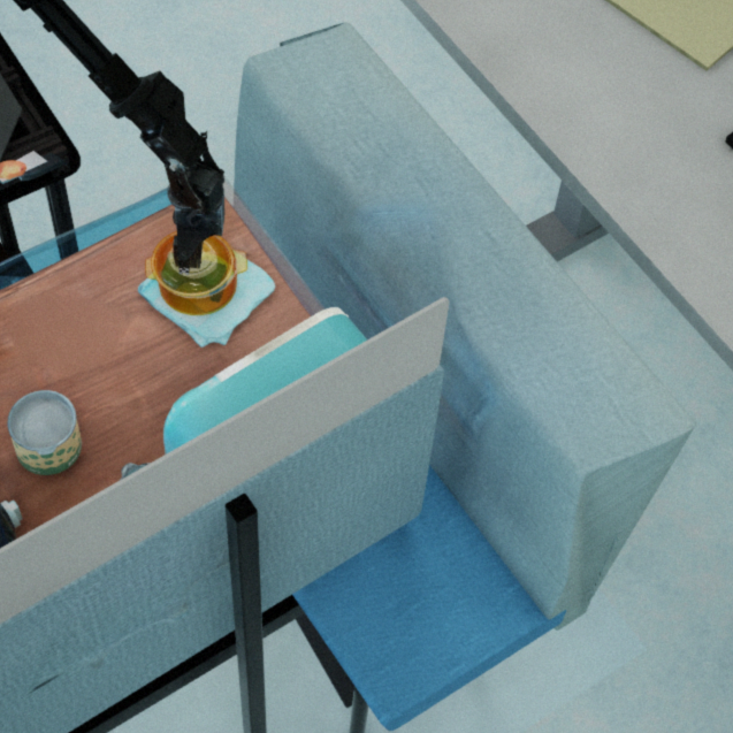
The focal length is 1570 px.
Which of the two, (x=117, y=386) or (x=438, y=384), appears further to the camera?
(x=117, y=386)

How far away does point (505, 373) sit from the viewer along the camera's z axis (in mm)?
1593

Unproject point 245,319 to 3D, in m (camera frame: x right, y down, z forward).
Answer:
(-0.130, -0.051, 1.686)

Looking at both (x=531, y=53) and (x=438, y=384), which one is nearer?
(x=438, y=384)

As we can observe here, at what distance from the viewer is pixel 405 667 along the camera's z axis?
1703mm

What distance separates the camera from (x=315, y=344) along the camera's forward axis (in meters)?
1.49

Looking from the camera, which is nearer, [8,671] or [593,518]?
[8,671]

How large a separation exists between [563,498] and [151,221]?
0.55 meters

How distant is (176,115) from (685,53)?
68.9 centimetres

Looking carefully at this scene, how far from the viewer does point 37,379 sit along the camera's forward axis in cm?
163.7

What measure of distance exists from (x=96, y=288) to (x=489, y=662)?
59.5 centimetres

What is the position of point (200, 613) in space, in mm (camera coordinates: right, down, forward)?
(-163, 243, 1538)

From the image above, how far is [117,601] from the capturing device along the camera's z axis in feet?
4.58

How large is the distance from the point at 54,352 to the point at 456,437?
446 millimetres

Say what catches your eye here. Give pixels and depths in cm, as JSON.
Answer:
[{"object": "orange pot", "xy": [189, 305], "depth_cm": 165.8}, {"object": "light blue cloth", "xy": [252, 288], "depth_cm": 169.8}]

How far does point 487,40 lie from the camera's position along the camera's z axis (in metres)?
1.87

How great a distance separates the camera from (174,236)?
160.6 cm

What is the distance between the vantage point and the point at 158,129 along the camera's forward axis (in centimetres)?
148.6
